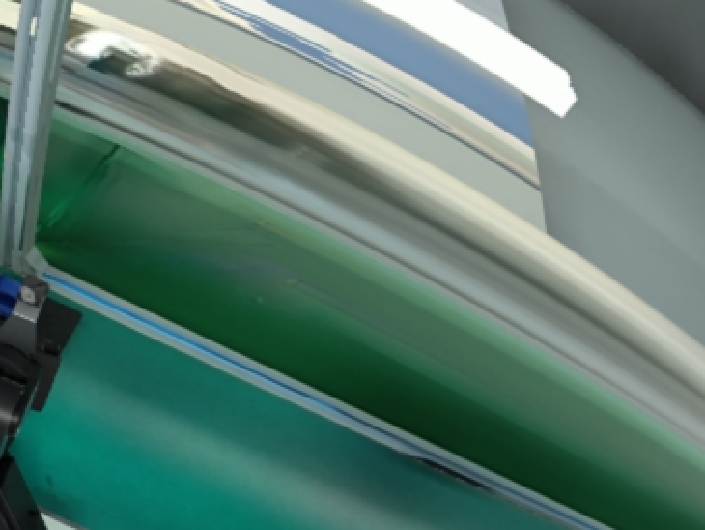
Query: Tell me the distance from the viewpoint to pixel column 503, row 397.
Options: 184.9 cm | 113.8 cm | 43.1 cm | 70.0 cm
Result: 113.8 cm
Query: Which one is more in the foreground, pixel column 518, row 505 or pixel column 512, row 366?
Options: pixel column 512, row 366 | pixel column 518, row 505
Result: pixel column 518, row 505
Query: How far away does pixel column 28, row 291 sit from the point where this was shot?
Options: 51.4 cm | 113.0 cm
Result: 51.4 cm
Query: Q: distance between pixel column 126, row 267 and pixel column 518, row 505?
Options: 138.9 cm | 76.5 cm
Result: 76.5 cm
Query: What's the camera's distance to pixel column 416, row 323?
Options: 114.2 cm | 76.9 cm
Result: 114.2 cm
